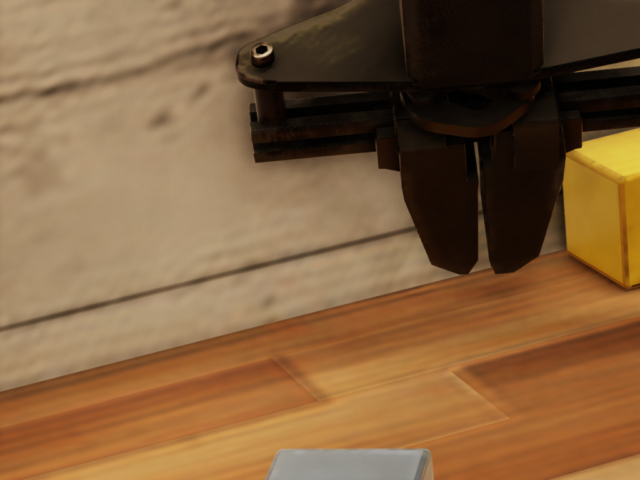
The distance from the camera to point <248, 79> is 0.555 m.
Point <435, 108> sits 0.555 m from the camera.
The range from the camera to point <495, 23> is 0.537 m.
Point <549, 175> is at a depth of 0.573 m.
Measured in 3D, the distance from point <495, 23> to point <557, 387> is 0.082 m.
